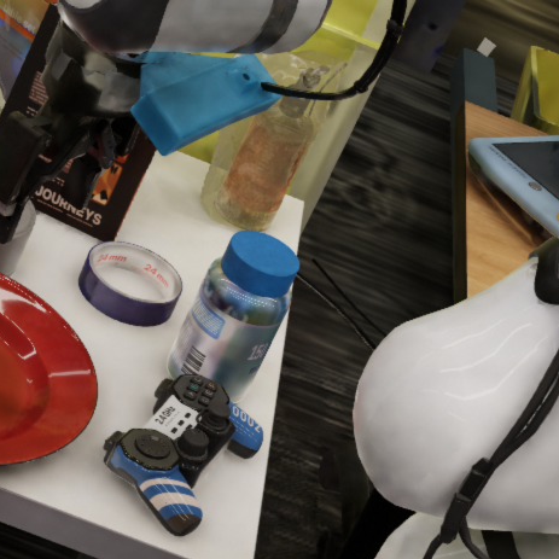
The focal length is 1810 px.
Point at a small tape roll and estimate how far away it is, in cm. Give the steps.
Location: (95, 256)
Edges: (83, 264), (176, 302)
Span in the image = √((176 - 83)² + (302 - 264)²) = 100 px
Real span ≈ 8.5 cm
Distance from the camera = focal length × real span / span in the image = 1810 × 8.5 / 100 = 153.8 cm
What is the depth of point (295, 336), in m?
3.050
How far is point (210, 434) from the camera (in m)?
1.385
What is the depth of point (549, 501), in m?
0.880
